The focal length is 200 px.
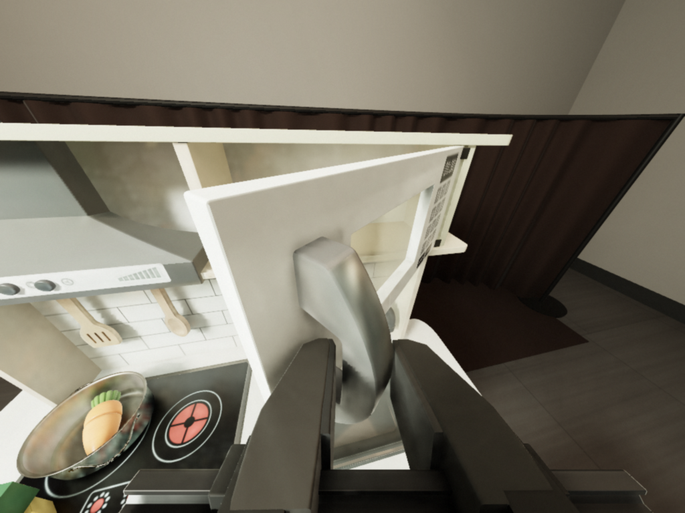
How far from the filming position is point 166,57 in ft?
3.33

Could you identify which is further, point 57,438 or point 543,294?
point 543,294

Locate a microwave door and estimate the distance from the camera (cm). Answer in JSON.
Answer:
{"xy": [361, 250], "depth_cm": 11.4}

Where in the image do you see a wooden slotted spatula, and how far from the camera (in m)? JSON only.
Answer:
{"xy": [91, 336], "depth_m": 0.318}

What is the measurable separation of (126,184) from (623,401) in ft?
5.68

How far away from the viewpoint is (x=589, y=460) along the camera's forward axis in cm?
69.2

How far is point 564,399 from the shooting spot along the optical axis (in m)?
0.85

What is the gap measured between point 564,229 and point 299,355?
1.64m

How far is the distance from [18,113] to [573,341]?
8.357ft

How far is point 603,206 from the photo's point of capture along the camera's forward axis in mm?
1025

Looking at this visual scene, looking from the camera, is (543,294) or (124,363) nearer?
(124,363)

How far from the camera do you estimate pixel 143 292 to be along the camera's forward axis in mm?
322

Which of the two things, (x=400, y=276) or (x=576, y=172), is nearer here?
(x=400, y=276)

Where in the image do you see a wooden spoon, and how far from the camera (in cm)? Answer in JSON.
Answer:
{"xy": [180, 327], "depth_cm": 34.5}

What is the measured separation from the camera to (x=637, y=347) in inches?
42.10

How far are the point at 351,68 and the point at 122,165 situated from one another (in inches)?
56.25

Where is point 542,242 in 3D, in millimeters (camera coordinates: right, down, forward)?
(1207, -87, 1201)

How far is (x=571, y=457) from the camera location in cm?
69.7

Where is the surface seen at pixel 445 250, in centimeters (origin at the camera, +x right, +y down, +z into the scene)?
(14.5, -0.9, 27.9)

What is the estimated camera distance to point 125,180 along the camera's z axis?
245mm
